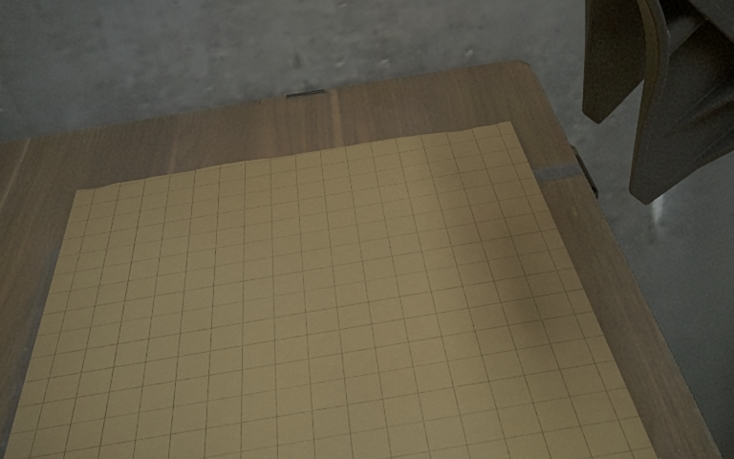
In this picture, how far from the camera is pixel (x=483, y=131) in cm?

87.6 cm.

In this picture, how far from the camera is pixel (x=28, y=329) in cm?

74.0 cm.

In this picture, how far from the camera is pixel (x=243, y=138) in cm?

93.1 cm.

In this picture, how far from the camera is pixel (x=487, y=154) in cm?

84.5 cm.

In this picture, how far from the camera is pixel (x=75, y=180) in cm?

91.1 cm.

In this picture, how far from the camera is pixel (x=572, y=384) in cm?

61.6 cm.

